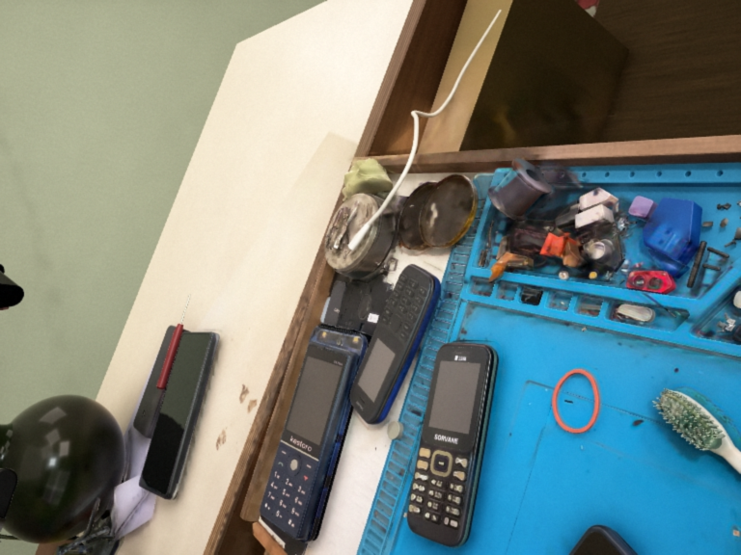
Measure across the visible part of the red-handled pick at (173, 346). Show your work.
Physical size ≈ 11.1 cm
Opposite edges: (160, 389), (190, 295)
Size in pixels = sqrt((190 - 160)^2 + (389 - 295)^2) = 99 px
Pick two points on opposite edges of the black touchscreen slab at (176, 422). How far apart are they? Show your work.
Physical size ≈ 16.9 cm
Opposite edges: (156, 494), (202, 331)
Size in pixels = sqrt((202 - 156)^2 + (494 - 331)^2) = 169 px
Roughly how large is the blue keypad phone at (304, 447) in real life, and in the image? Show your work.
Physical size ≈ 13.6 cm
Opposite edges: (281, 529), (334, 346)
Size in pixels = sqrt((334 - 281)^2 + (529 - 346)^2) = 191 px
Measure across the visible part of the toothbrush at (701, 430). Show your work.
Physical size ≈ 1.5 cm
Opposite edges: (690, 444), (714, 417)
Size in pixels = sqrt((714 - 690)^2 + (444 - 417)^2) = 36 px
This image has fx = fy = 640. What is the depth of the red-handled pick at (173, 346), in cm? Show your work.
Distance = focal length * physical size / size in pixels = 640 * 11.1 / 99 = 71.8 cm
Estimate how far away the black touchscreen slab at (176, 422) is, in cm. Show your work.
Distance = focal length * physical size / size in pixels = 640 * 16.9 / 169 = 64.0 cm
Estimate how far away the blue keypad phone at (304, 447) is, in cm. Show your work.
Distance = focal length * physical size / size in pixels = 640 * 13.6 / 191 = 45.6 cm
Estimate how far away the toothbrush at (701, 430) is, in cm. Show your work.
Distance = focal length * physical size / size in pixels = 640 * 1.5 / 36 = 26.7 cm
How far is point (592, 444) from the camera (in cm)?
30.4
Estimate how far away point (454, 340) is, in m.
0.40
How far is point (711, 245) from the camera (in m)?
0.29
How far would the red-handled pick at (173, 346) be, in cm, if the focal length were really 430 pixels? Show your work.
Distance = focal length * physical size / size in pixels = 430 * 11.1 / 99 = 48.2 cm
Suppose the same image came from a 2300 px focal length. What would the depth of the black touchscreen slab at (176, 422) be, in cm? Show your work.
Distance = focal length * physical size / size in pixels = 2300 * 16.9 / 169 = 230.0 cm
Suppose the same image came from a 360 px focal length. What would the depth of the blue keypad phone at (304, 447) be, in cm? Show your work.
Distance = focal length * physical size / size in pixels = 360 * 13.6 / 191 = 25.6 cm
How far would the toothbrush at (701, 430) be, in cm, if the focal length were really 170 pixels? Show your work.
Distance = focal length * physical size / size in pixels = 170 * 1.5 / 36 = 7.1 cm
